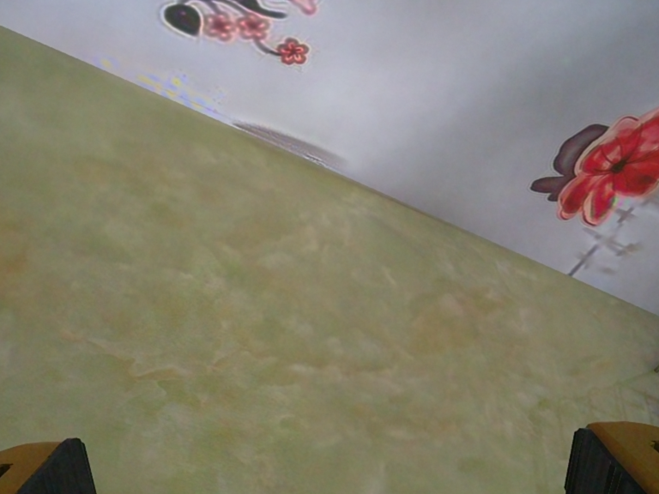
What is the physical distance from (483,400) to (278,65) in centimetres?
26.4

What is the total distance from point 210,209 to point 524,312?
0.258 meters

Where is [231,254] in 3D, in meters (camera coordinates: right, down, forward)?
(-0.062, 0.005, 0.479)

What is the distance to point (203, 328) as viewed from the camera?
1.421ft

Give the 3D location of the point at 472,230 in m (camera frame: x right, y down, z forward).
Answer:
(0.115, -0.014, 0.623)

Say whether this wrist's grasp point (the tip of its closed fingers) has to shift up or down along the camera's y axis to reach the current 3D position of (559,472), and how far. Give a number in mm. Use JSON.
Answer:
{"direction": "down", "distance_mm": 120}

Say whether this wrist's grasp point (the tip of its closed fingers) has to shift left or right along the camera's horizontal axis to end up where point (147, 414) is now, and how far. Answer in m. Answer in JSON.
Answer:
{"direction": "left", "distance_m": 0.091}

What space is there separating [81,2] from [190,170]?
0.128 m

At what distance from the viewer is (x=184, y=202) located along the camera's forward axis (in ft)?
1.598

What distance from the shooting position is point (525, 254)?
2.101ft

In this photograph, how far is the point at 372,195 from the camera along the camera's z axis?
0.590 metres

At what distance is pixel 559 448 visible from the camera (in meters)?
0.516

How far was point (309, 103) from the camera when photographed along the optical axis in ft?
1.783

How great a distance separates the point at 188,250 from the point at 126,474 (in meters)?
0.149

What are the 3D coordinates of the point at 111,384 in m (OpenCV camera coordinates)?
(-0.110, 0.069, 0.383)

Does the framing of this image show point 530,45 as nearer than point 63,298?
No

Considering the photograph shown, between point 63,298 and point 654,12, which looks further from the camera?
point 654,12

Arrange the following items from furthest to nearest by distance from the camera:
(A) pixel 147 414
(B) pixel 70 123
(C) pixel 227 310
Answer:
(B) pixel 70 123 > (C) pixel 227 310 > (A) pixel 147 414

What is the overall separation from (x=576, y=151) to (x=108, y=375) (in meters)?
0.370

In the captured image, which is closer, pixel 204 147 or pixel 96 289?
pixel 96 289

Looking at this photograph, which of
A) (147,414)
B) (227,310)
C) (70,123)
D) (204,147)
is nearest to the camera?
(147,414)

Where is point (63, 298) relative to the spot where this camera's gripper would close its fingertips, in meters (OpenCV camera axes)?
(-0.140, 0.001, 0.305)

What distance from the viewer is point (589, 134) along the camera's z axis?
0.556m

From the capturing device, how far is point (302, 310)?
18.88 inches

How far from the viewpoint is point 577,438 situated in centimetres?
9.2

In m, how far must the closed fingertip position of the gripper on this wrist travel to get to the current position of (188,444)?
0.306

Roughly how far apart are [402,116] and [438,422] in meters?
0.215
